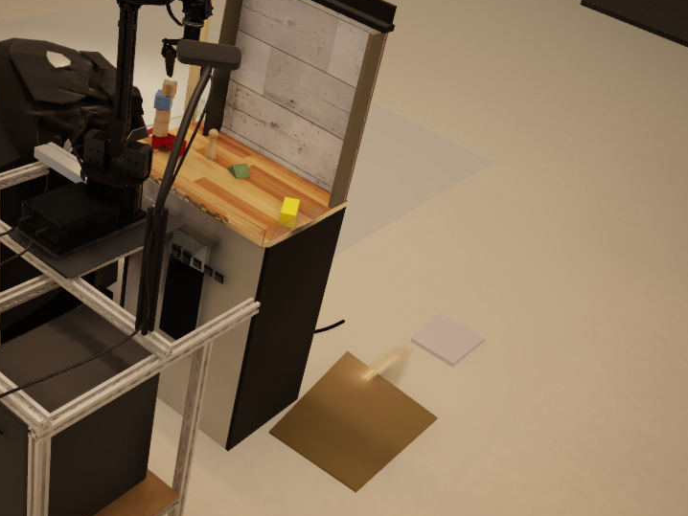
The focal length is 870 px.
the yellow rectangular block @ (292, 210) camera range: 158 cm
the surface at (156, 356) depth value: 125 cm
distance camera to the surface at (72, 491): 133 cm
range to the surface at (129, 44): 129 cm
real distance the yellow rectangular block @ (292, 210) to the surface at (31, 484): 66 cm
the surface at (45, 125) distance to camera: 172 cm
